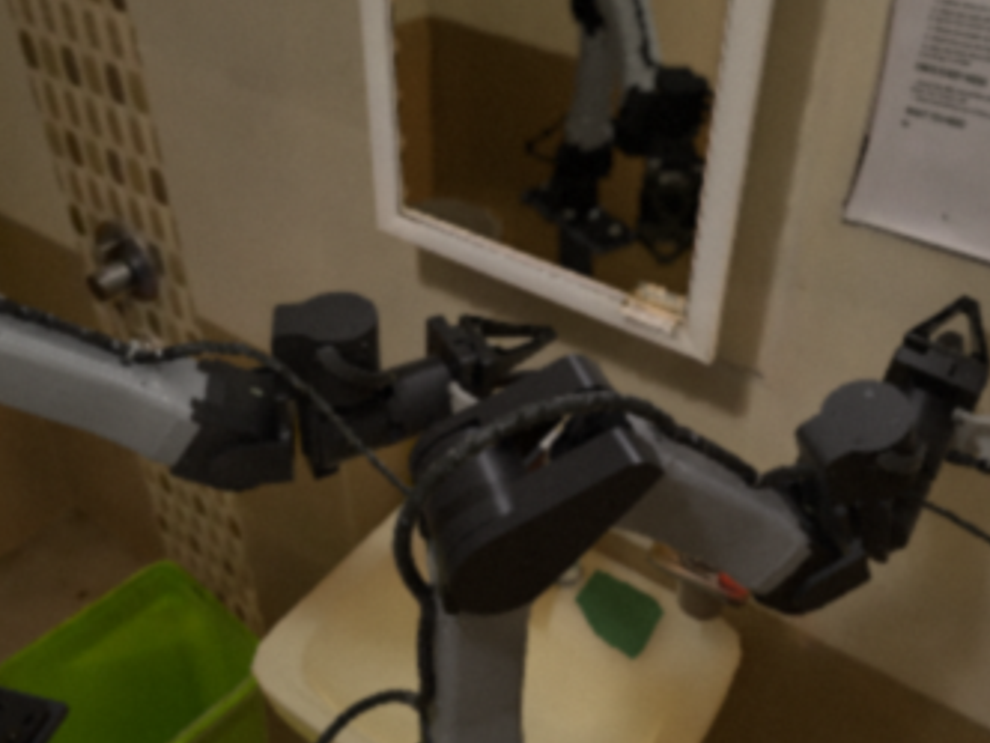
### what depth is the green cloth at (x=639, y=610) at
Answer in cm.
Seen from the camera, the green cloth at (x=639, y=610) lies at a depth of 115.7 centimeters.

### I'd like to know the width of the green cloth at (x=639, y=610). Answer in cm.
Measured across, the green cloth at (x=639, y=610) comes to 10.2 centimeters.

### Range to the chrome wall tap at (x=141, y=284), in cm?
From the lens, the chrome wall tap at (x=141, y=284) is about 155.5 centimeters away.

